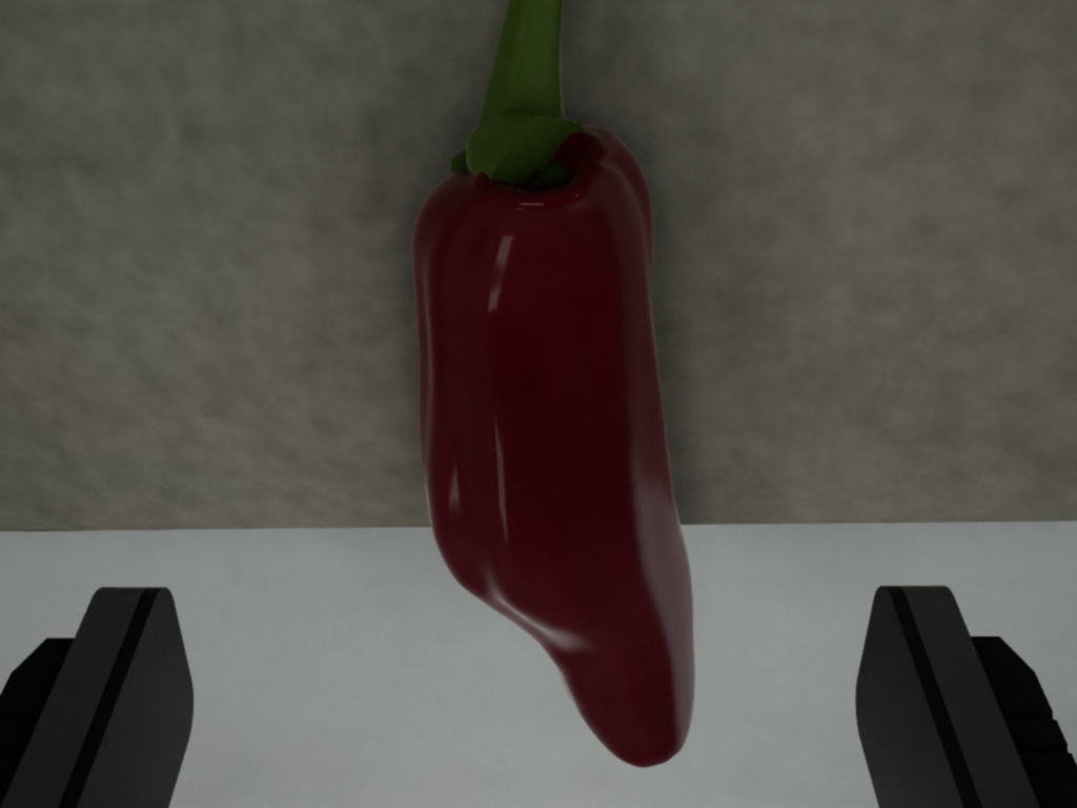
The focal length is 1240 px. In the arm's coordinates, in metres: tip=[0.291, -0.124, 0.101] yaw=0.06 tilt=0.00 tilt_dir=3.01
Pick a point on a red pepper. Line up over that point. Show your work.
Red pepper: at (544, 357)
Going straight down, the gripper lands at: (528, 385)
Gap right in the image: about 0.002 m
Gap up in the image: about 0.005 m
Image right, in the arm's axes = (cos(yaw), sin(yaw)) = (cos(0.06), sin(0.06)) = (0.998, 0.060)
Image up, in the arm's axes = (-sin(yaw), cos(yaw)) = (-0.060, 0.998)
Move = gap right * image right + gap up * image up = 0.002 * (0.998, 0.060) + 0.005 * (-0.060, 0.998) = (0.002, 0.005) m
Target = tip + move = (0.291, -0.124) + (0.002, 0.005) = (0.293, -0.119) m
Length of the move = sqrt(0.002^2 + 0.005^2) = 0.005 m
Already lined up (within 0.02 m)? 0.005 < 0.02, so yes
